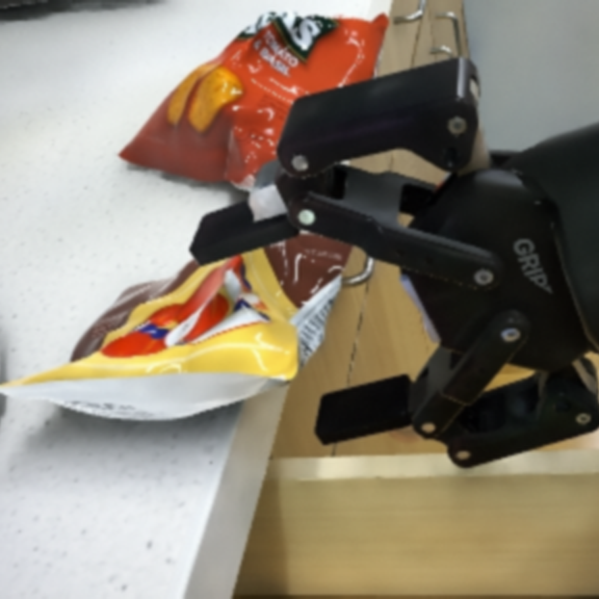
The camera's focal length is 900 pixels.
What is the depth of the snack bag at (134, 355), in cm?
34.3
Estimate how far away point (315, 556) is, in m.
0.434
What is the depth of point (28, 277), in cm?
44.8
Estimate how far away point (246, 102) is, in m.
0.444
